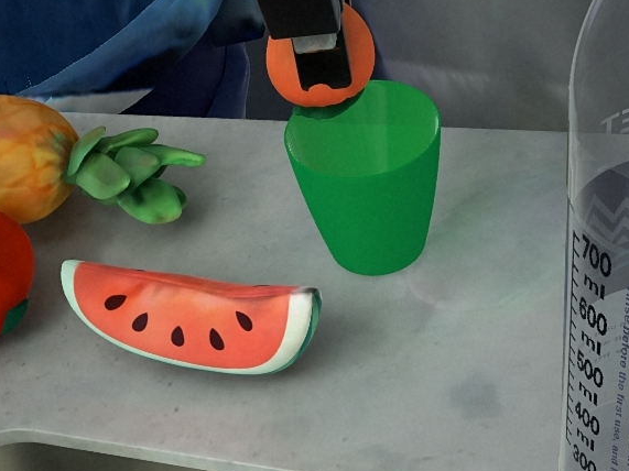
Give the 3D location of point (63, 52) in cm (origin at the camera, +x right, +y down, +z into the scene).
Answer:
(-31.4, -23.0, 130.4)

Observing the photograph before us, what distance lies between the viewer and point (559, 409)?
480 mm

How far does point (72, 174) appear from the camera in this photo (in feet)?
1.963

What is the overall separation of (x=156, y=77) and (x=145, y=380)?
0.385 m

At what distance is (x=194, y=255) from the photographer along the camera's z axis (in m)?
0.589

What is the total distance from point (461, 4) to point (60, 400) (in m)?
0.607

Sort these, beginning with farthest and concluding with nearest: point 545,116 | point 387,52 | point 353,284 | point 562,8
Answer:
point 387,52 > point 545,116 > point 562,8 > point 353,284

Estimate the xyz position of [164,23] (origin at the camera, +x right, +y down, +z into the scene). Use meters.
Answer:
(-0.120, -0.170, 0.844)

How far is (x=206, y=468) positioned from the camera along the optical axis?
49.3 cm

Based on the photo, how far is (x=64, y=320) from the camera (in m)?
0.567

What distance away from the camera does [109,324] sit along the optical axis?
509 millimetres

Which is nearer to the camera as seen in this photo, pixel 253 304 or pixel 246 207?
pixel 253 304

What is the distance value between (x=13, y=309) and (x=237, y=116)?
1.655 feet

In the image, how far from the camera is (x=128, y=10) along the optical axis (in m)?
1.233

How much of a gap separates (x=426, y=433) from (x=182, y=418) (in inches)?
4.65

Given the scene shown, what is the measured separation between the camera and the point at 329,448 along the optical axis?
481 mm

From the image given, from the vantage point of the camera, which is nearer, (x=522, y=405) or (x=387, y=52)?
(x=522, y=405)
